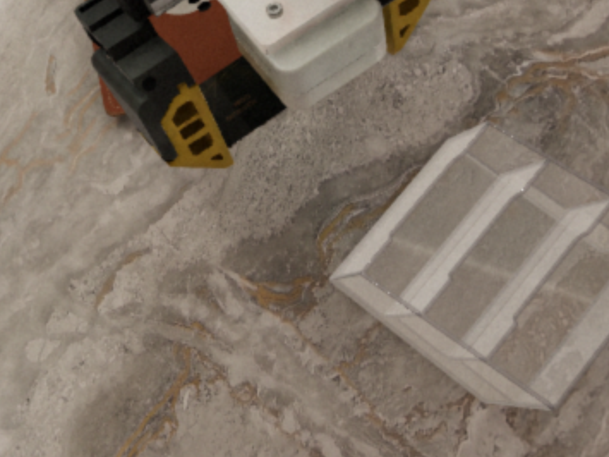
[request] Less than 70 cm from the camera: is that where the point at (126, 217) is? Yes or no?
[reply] yes
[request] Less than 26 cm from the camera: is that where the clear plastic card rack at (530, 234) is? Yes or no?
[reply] no
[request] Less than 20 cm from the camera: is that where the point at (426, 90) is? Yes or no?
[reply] no
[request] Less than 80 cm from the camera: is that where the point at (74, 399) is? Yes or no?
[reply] yes
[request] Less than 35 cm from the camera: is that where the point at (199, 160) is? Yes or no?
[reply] no
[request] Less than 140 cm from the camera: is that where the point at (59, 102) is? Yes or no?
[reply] yes
